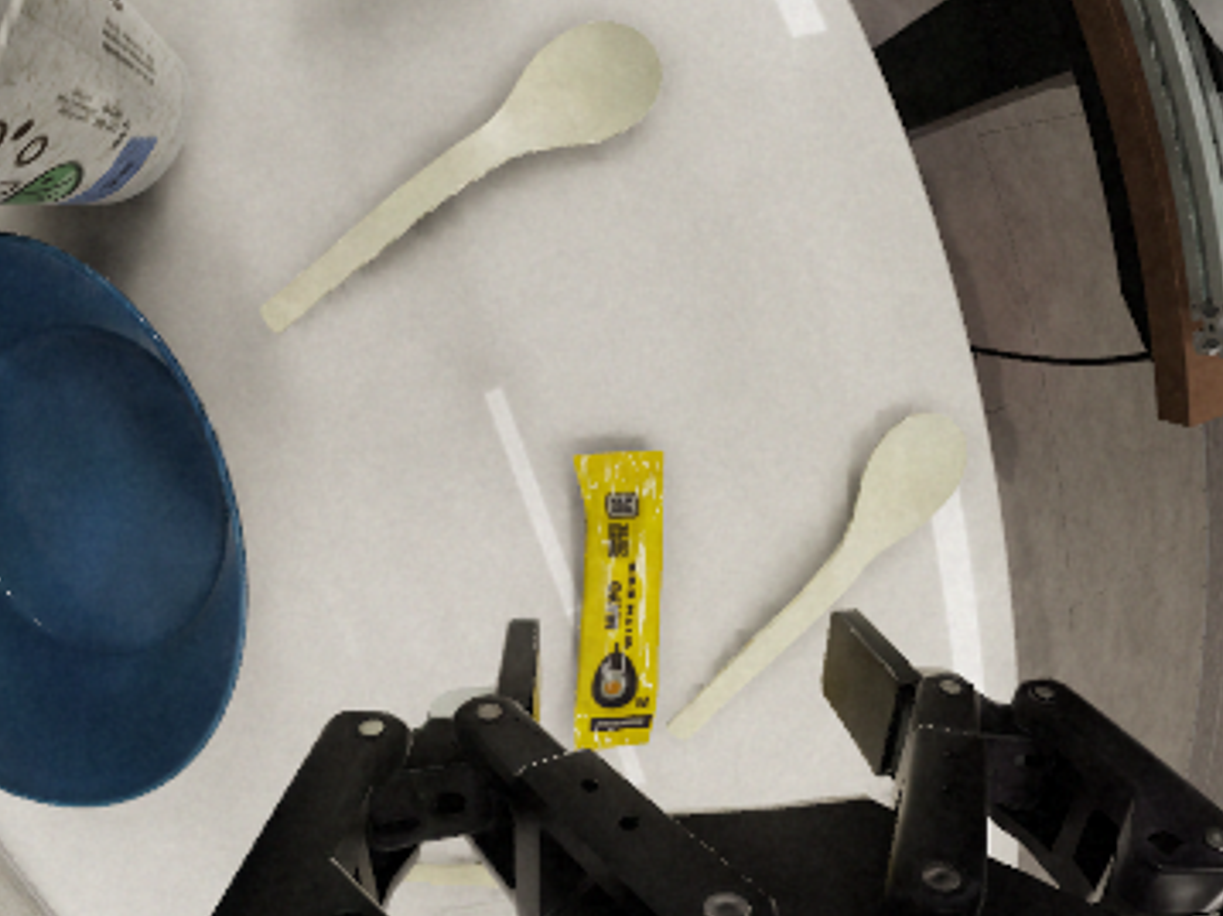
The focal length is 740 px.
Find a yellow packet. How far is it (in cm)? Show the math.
Pixel: (630, 685)
Edge pixels: (585, 601), (659, 601)
Span in the image = 659 - 585 = 74 px
True span ≈ 2.5 cm
Depth = focal length × true span / span in the image = 740 × 2.5 / 74 = 25.0 cm
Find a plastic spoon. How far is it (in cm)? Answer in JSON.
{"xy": [579, 80], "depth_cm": 19.8}
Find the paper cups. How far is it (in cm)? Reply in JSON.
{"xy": [90, 83], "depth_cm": 13.3}
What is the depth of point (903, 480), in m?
0.231
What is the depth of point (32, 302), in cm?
18.8
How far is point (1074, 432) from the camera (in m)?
1.086
